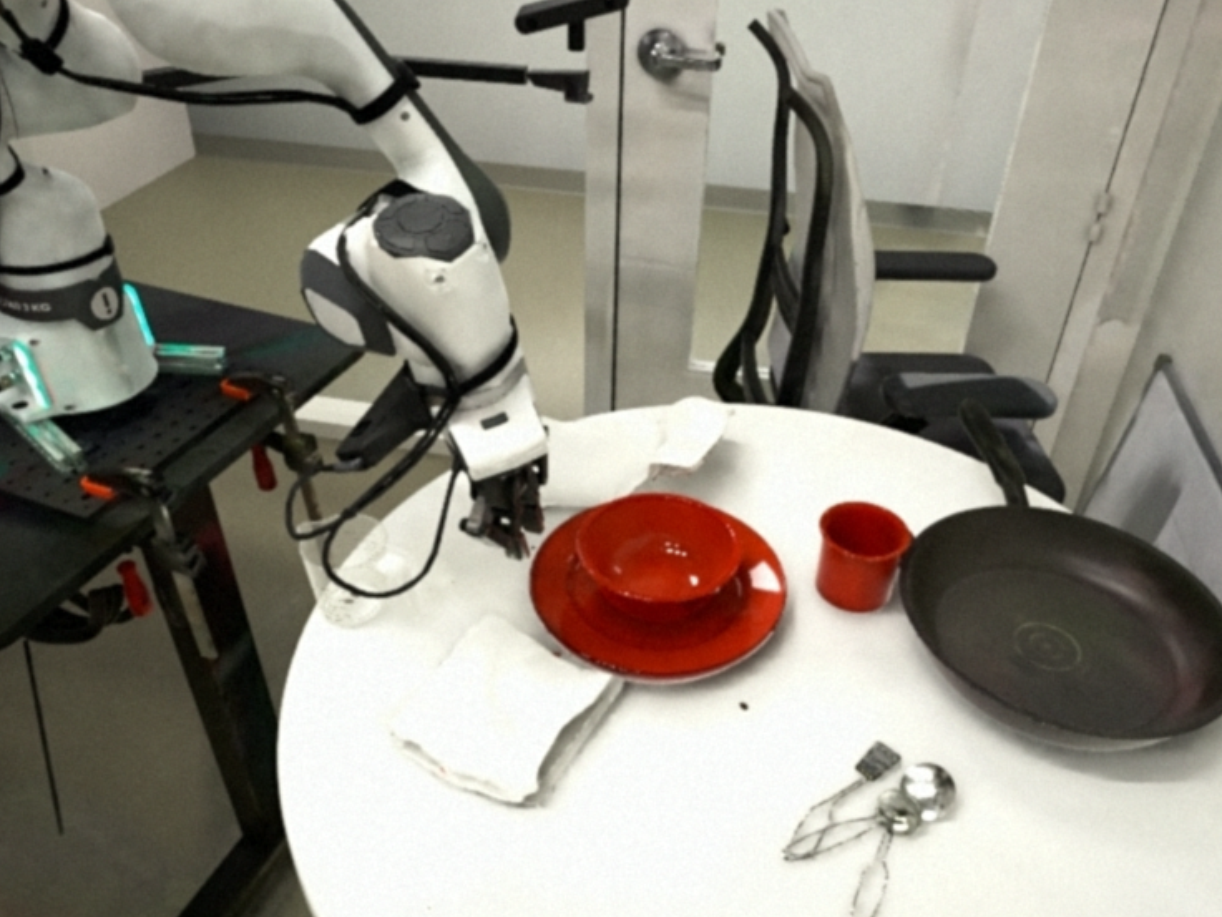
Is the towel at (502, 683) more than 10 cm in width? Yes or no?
Yes.

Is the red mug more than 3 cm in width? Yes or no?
Yes.

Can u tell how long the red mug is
11.5 cm.

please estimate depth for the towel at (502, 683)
90.0 cm.

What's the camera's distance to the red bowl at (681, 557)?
105.2 cm.

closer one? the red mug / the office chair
The red mug.

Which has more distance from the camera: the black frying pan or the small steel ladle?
The black frying pan.

